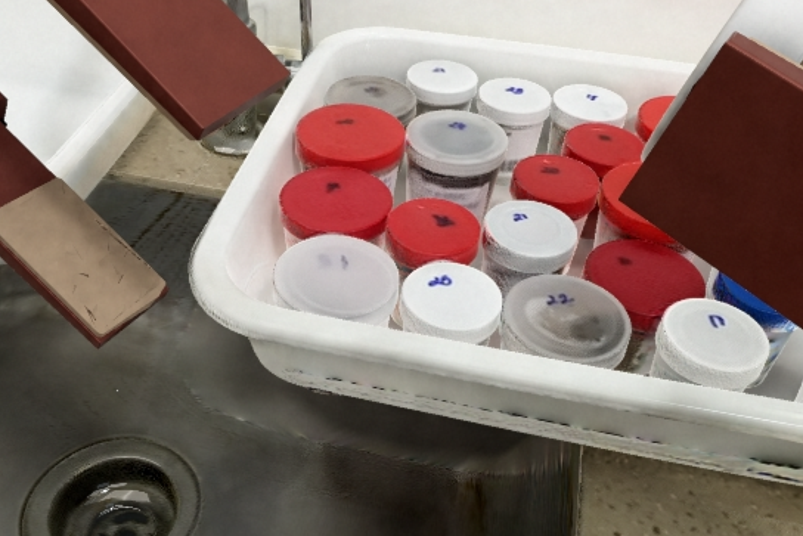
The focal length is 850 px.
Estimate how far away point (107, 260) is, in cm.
20.8
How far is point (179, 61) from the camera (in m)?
0.140
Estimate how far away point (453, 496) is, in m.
0.467
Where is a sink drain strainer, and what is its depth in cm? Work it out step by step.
Position in the image: (133, 530)
Edge pixels: (23, 514), (200, 514)
Span in the image = 200 − 23 = 177 px
Real span ≈ 9.4 cm
Distance from the camera = focal length × real span / span in the image = 850 × 9.4 / 177 = 45.1 cm
